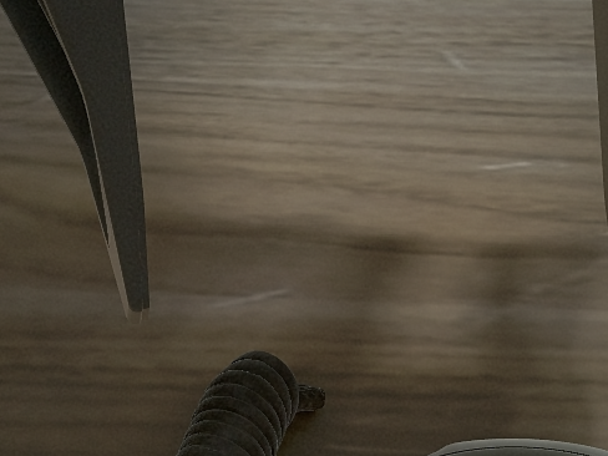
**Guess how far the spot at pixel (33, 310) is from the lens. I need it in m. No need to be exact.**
About 0.61 m

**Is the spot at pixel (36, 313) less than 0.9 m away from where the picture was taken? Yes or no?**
Yes

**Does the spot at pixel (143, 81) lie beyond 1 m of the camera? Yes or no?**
No

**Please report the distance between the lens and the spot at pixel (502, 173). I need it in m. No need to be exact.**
About 0.65 m

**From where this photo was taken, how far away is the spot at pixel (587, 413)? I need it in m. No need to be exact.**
About 0.59 m

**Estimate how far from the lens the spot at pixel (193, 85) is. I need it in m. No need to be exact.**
About 0.67 m

